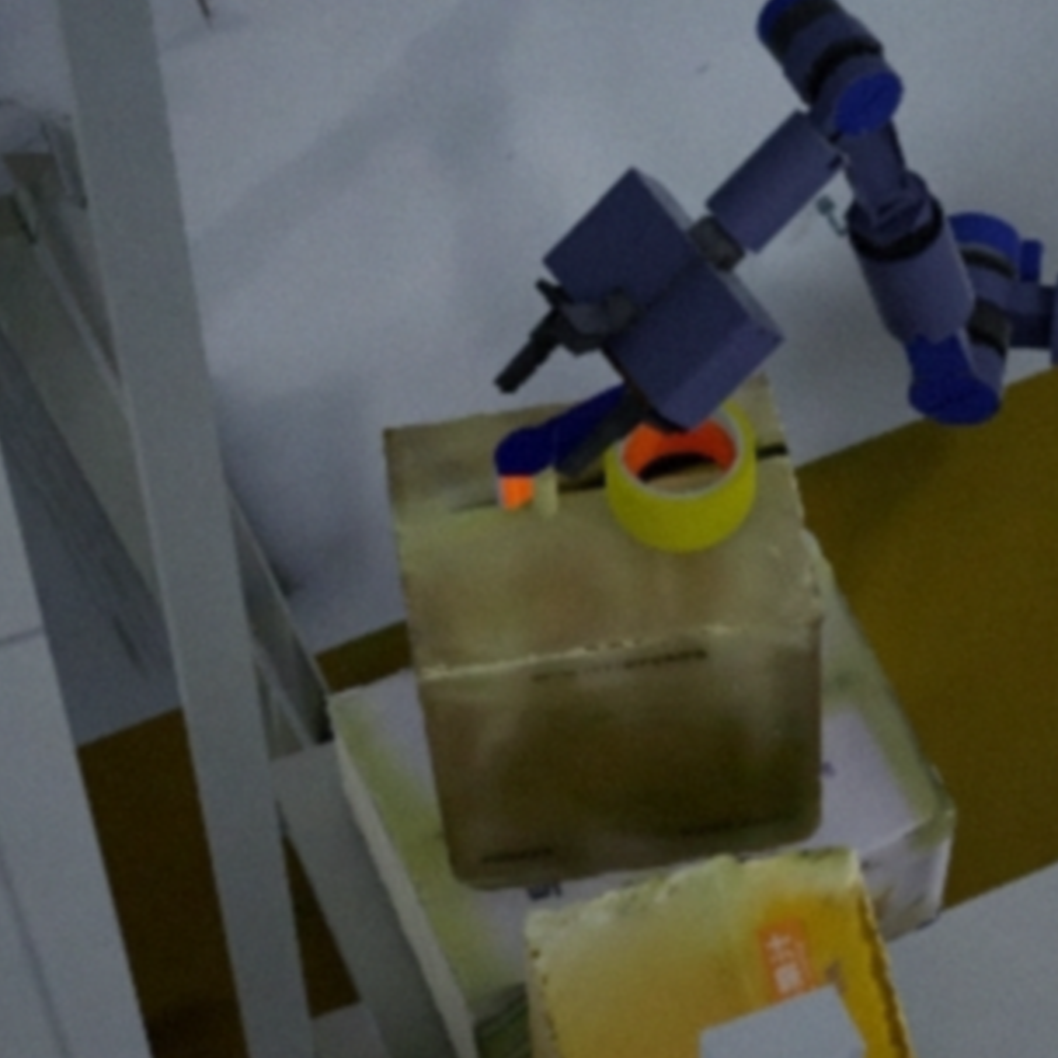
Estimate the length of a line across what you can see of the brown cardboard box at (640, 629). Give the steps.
Physical size ≈ 26.0 cm
Opposite edges: (411, 663), (820, 603)
Size in the image = √((820 − 411)² + (663 − 603)²) = 413 px
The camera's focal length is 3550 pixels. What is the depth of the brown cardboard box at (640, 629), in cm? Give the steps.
Depth = focal length × physical size ÷ size in the image = 3550 × 26.0 ÷ 413 = 223.5 cm
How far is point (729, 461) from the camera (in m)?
2.26
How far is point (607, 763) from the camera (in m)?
2.33
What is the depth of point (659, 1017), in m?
2.14
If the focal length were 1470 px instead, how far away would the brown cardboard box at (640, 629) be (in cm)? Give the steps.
Depth = focal length × physical size ÷ size in the image = 1470 × 26.0 ÷ 413 = 92.5 cm
